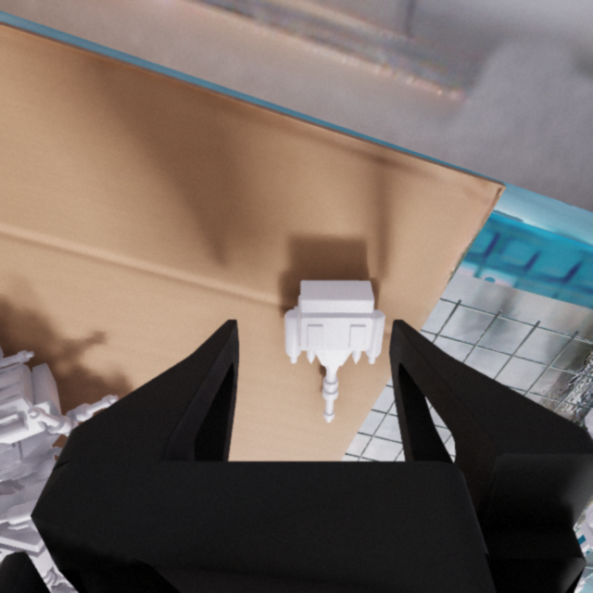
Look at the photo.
The left/right gap between the gripper fingers and the spot at x=134, y=269 measures 6.2 cm to the left.
From the fingertips, the distance to the spot at x=491, y=201 comes to 6.9 cm.
To grasp the spot at x=46, y=359, the jaws have to slide left.
